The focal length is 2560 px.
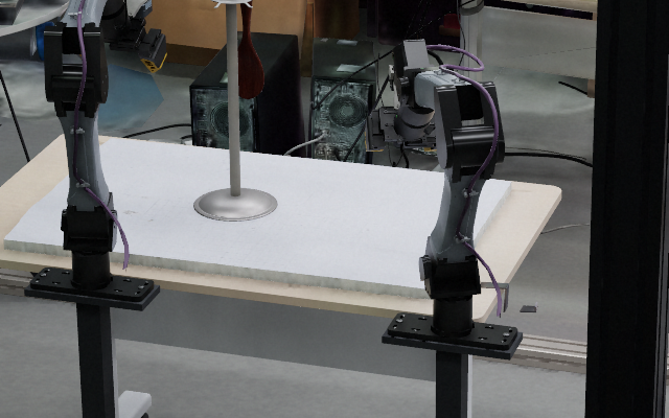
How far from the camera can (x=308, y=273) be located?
14.136ft

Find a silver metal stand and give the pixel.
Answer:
(227, 202)

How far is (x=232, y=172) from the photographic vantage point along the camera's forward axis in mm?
4551

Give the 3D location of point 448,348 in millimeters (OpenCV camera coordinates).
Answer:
(180, 220, 4025)

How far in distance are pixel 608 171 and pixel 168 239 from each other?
5.593 feet

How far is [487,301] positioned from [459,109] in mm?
527

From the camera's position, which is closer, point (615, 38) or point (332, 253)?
point (615, 38)

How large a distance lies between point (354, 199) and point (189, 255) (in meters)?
0.375

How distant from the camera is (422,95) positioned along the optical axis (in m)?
3.996

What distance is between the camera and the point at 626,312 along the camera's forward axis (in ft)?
9.509

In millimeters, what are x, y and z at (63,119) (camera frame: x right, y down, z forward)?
(-432, -142, 4073)

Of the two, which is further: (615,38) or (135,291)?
(135,291)

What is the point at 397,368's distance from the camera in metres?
4.743

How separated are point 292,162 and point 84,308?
26.87 inches

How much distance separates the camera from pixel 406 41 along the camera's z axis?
4.125 m

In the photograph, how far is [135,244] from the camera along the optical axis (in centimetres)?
442.9

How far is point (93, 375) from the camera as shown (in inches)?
168.41

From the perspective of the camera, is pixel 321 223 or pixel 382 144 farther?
pixel 321 223
